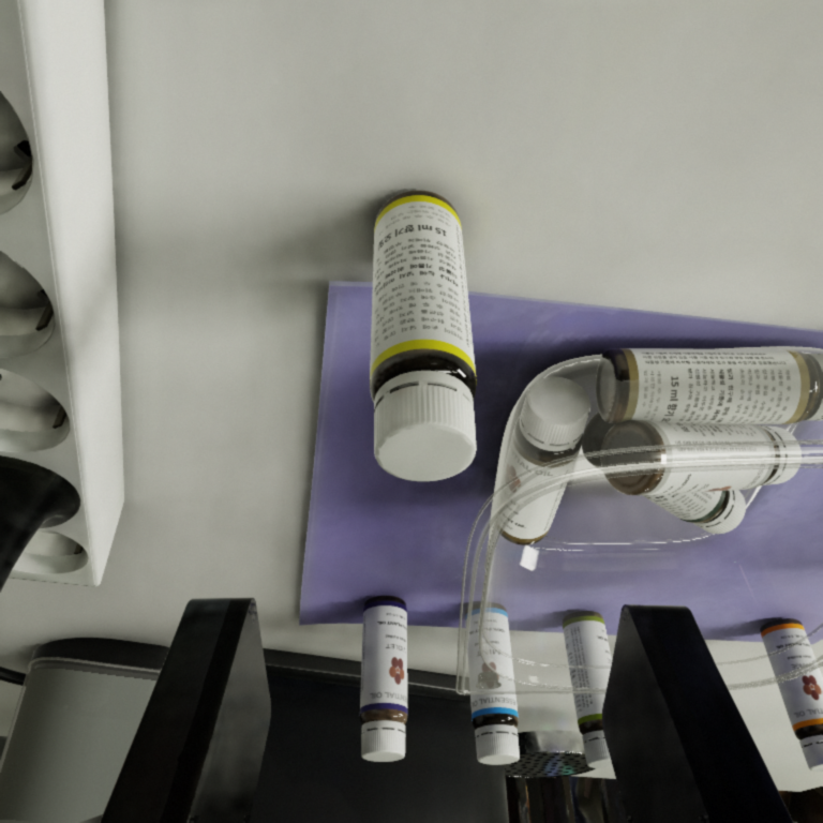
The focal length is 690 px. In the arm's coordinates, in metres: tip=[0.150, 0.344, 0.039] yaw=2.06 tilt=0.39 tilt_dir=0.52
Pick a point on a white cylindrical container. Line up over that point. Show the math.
White cylindrical container: pixel (402, 315)
Spot straight below the gripper: (416, 118)
Gap right in the picture ≈ -0.004 m
Gap up in the picture ≈ -0.020 m
Picture right, in the arm's axes = (cos(yaw), sin(yaw)) = (cos(2.06), sin(2.06)) = (-0.470, 0.883)
Picture up, in the arm's axes = (-sin(yaw), cos(yaw)) = (-0.883, -0.470)
Move = gap right × picture right + gap up × picture up = -0.004 × (-0.470, 0.883) + (-0.020) × (-0.883, -0.470) = (0.020, 0.006) m
New position = tip + move = (0.150, 0.344) + (0.020, 0.006) = (0.170, 0.350) m
Length of the move = √(0.020² + 0.006²) = 0.021 m
Lined up already (within 0.02 m)? 0.021 ≥ 0.02, so no
